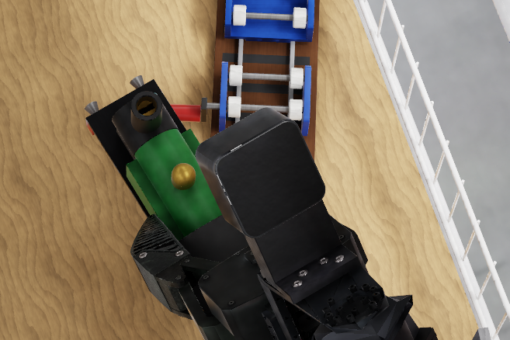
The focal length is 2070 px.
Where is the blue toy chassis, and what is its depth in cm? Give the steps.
Pixel: (258, 11)
Edges: (226, 5), (314, 9)
Size in the image = √((314 - 226)² + (9 - 5)²) = 88 px
Real size ≈ 5.6 cm
Depth = focal length × real size / size in the image = 2070 × 5.6 / 88 = 131.7 cm
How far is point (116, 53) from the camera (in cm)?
133.3
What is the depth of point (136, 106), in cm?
118.1
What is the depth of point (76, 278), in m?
1.28
